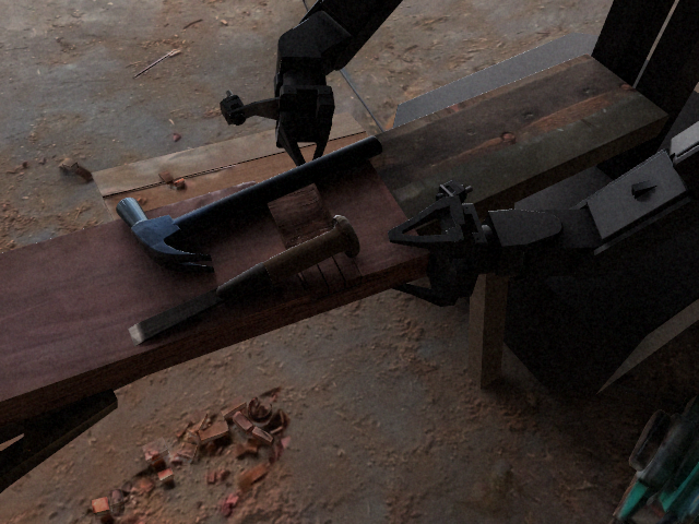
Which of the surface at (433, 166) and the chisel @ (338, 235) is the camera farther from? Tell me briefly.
The surface at (433, 166), by depth.
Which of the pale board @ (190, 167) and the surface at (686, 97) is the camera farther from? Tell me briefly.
The pale board @ (190, 167), by depth.
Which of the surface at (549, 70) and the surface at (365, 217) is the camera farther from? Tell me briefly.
The surface at (549, 70), by depth.
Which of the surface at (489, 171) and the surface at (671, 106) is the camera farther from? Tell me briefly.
The surface at (671, 106), by depth.
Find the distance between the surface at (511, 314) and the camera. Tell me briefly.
Roughly 1024 mm.
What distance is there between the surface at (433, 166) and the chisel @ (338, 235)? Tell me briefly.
The distance is about 242 mm.
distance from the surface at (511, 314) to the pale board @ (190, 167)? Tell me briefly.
Approximately 696 mm.
